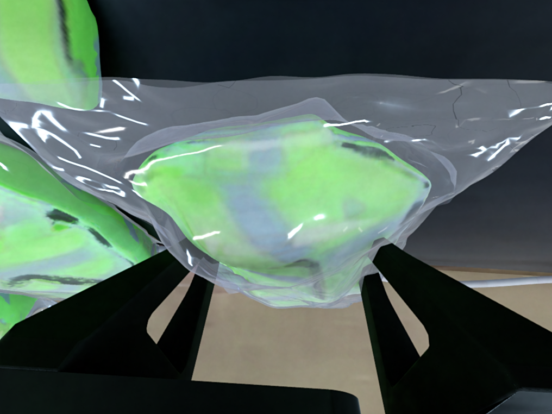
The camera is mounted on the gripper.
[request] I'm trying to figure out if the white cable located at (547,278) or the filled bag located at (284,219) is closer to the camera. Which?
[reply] the filled bag
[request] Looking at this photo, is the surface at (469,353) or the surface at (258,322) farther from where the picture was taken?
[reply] the surface at (258,322)
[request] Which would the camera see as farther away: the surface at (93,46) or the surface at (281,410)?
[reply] the surface at (93,46)
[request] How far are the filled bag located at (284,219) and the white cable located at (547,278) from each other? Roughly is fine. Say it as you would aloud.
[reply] twenty-eight centimetres
